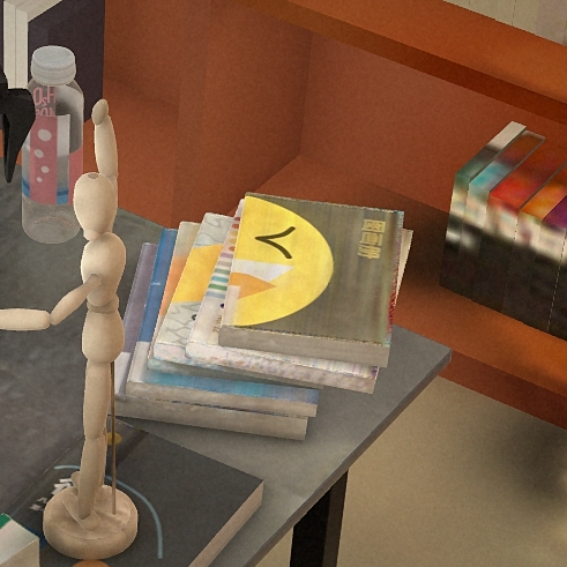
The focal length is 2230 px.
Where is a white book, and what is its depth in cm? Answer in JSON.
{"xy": [243, 359], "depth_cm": 190.0}
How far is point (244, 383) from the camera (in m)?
1.94
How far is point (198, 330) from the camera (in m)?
1.91
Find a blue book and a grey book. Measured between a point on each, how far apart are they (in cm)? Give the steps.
Blue book: at (154, 381), depth: about 193.1 cm
Grey book: at (285, 295), depth: about 193.1 cm
Gap in the image plane: about 13.7 cm
Depth gap = 193.1 - 193.1 = 0.0 cm
Distance = sqrt(gap in the image plane^2 + depth gap^2) = sqrt(13.7^2 + 0.0^2) = 13.7 cm
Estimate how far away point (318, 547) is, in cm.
215.3
